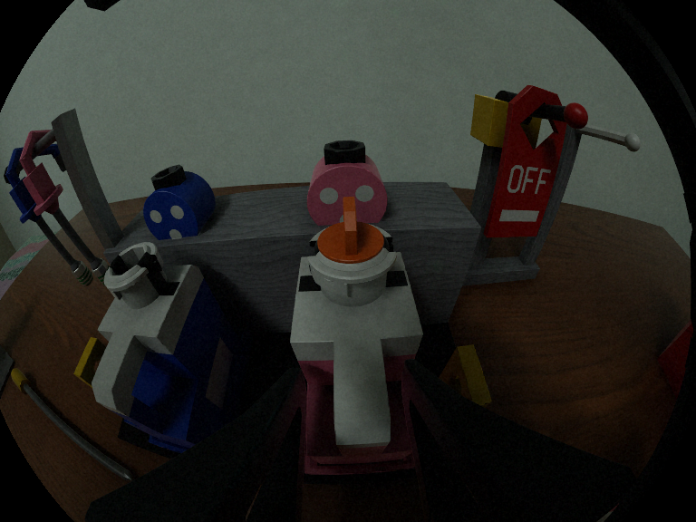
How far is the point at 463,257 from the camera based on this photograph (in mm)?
143

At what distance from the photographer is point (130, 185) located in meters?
0.421

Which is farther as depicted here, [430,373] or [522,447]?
[430,373]

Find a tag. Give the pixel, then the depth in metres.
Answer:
(510, 198), 0.129 metres

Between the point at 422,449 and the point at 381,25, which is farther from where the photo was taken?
the point at 381,25

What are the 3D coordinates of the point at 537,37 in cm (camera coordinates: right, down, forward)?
(26.1, -30.7, 19.3)

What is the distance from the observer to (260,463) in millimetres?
40

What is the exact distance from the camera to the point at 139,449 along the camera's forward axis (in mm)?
106

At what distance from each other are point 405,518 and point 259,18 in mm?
510

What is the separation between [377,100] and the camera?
30.4 cm

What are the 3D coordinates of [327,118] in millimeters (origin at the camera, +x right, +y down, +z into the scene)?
(-29, -200, 328)

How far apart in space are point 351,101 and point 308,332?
0.328 m

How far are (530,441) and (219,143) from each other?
18.41 inches

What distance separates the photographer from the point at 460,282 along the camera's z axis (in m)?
0.157

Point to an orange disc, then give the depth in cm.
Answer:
[335, 237], 9.2 cm

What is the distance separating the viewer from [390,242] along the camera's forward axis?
0.099 metres

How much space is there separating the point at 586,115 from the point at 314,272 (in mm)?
139

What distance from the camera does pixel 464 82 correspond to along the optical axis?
26.7cm

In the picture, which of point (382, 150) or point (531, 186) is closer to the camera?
point (531, 186)
